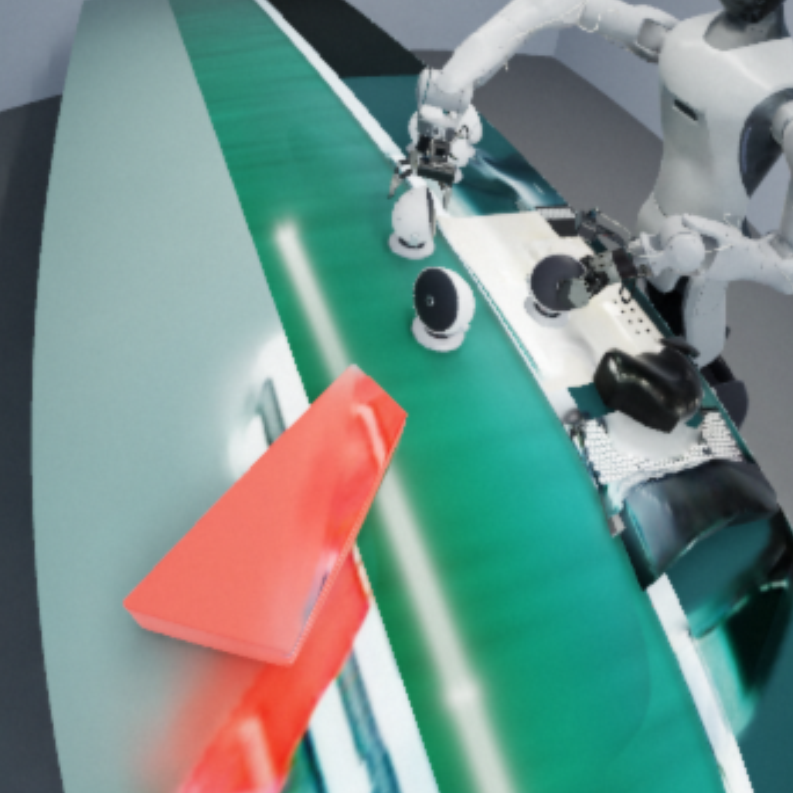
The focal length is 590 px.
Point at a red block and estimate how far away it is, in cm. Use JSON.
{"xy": [246, 601], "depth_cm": 68.9}
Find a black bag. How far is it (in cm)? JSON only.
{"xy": [675, 381], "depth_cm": 92.8}
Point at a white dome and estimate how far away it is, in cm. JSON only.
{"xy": [409, 216], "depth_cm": 106.6}
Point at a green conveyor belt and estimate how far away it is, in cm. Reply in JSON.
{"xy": [474, 518], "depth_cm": 85.2}
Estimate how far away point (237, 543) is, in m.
0.727
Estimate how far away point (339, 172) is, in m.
1.325
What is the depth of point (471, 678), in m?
0.730
